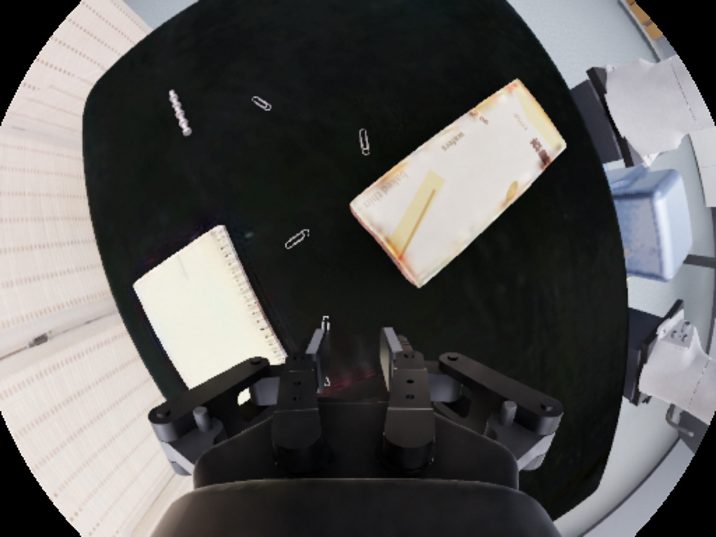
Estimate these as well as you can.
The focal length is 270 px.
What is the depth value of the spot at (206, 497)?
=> 0.020 metres.
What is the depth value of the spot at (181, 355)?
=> 0.258 metres.
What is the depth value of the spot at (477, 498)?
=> 0.020 metres.
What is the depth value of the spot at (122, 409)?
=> 0.352 metres.
